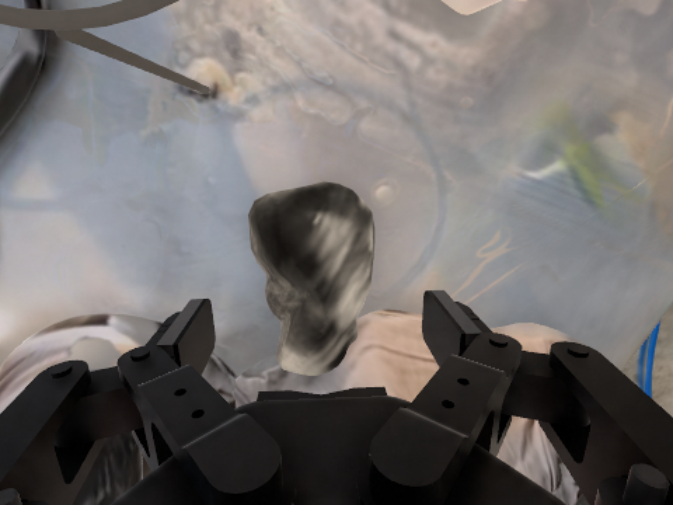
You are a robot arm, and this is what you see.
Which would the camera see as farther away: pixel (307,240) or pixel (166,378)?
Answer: pixel (307,240)
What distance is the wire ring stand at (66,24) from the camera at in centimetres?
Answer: ~9.4 cm
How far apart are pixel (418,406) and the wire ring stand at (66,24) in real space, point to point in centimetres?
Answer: ~12.9 cm
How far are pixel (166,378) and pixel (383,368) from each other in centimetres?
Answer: ~16.5 cm
